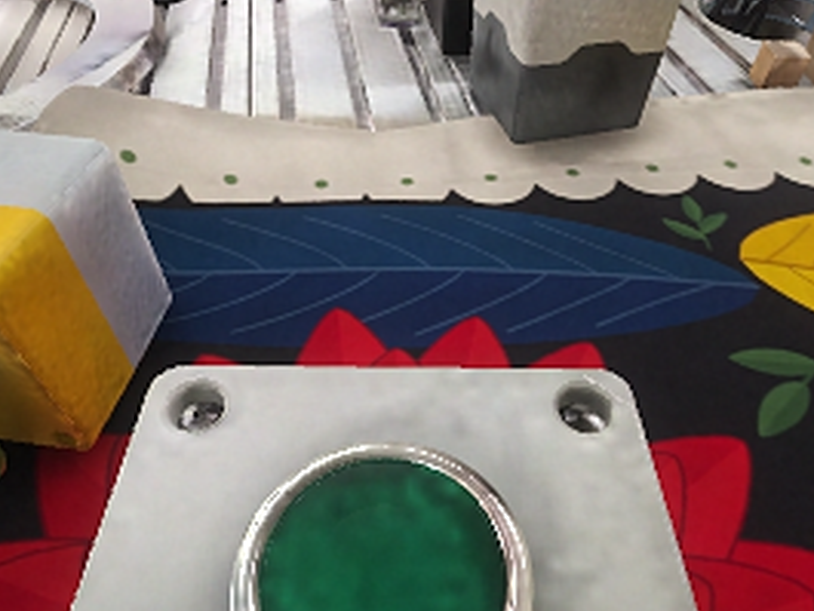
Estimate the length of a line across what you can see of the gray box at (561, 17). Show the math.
True span ≈ 9.8 cm
Endpoints: (473, 10), (672, 26)
Span in the image = √((672 − 473)² + (26 − 10)²) = 200 px
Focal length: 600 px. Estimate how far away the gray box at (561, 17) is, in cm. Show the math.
Distance = focal length × true span ÷ span in the image = 600 × 9.8 ÷ 200 = 29.4 cm
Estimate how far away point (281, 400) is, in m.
0.083
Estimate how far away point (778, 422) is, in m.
0.198
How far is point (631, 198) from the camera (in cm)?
27.6
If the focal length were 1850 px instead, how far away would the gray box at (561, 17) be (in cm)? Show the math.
Distance = focal length × true span ÷ span in the image = 1850 × 9.8 ÷ 200 = 90.7 cm
